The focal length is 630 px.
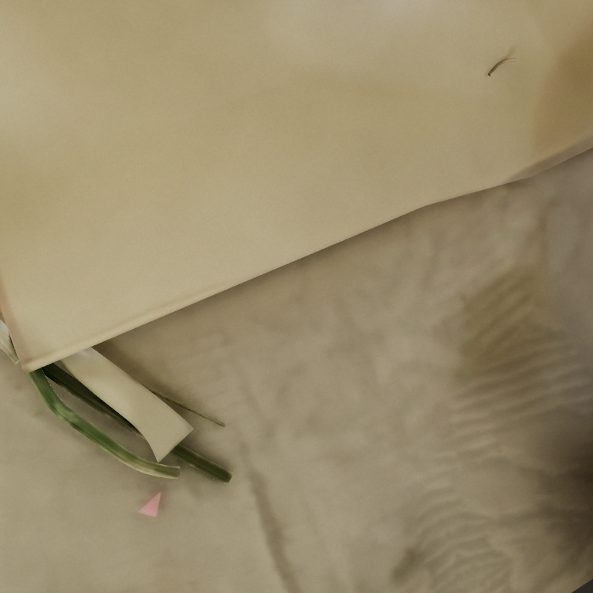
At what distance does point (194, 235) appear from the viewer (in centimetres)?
25.3

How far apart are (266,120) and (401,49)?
0.07 meters

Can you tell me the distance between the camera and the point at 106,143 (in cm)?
25.3

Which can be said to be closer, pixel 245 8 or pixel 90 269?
pixel 90 269

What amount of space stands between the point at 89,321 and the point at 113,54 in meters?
0.11

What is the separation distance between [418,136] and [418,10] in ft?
0.17

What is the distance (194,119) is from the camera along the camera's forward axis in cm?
25.9

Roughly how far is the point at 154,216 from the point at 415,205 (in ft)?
0.36

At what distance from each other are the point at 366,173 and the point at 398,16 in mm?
68

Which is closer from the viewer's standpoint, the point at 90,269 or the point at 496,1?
the point at 90,269

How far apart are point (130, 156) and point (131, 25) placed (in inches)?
2.23

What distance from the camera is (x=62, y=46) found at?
0.841ft

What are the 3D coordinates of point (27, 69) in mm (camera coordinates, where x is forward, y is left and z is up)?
(253, 109, 92)

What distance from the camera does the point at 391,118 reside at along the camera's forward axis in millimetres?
267

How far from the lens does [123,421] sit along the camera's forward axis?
26.0 cm

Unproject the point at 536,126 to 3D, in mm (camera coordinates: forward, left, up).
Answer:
(269, -103, 73)

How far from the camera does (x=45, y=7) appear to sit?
0.846ft

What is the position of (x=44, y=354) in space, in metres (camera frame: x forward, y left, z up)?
(0.235, 0.094, -0.022)

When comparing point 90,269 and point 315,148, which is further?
point 315,148

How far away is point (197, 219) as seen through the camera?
254mm

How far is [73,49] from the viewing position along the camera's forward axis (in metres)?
0.26
